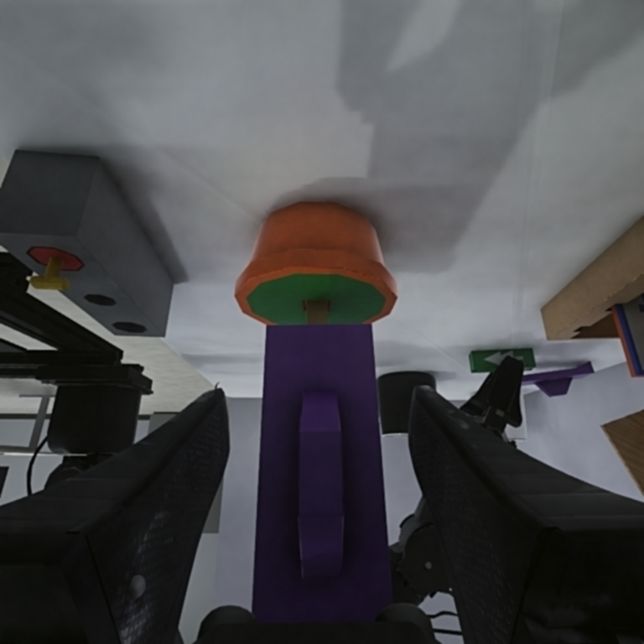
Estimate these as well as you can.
What depth does the camera see the pot at pixel (x=298, y=265) at?
17.5 centimeters
Give the depth of the point at (x=352, y=558) relative to the camera.
9.6 centimeters
How much deeper does the yellow handle at pixel (x=54, y=281) sit in the image than the purple plate at pixel (x=340, y=532)?
8.2 centimeters
Can you measure the pot at pixel (x=298, y=265) to the purple plate at pixel (x=340, y=532)?
11.8 centimeters
How far from the camera would you say the grey box at pixel (x=111, y=257) is?
18.8 centimeters
What's the depth to the point at (x=448, y=145)?
16.6 centimeters
